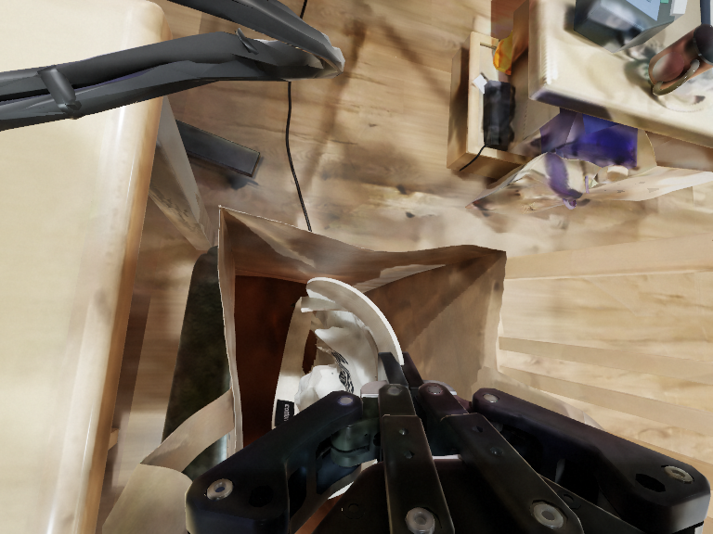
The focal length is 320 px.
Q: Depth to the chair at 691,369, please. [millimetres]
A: 293 mm or so.
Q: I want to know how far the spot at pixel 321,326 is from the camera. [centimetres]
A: The spot at pixel 321,326 sits about 41.8 cm away.
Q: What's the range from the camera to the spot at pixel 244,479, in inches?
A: Roughly 3.0 in from the viewpoint.
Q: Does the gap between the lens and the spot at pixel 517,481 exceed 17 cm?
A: no
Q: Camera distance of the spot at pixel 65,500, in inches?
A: It's 7.4 in away.
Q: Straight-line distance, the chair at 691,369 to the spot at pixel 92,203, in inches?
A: About 19.6 in.
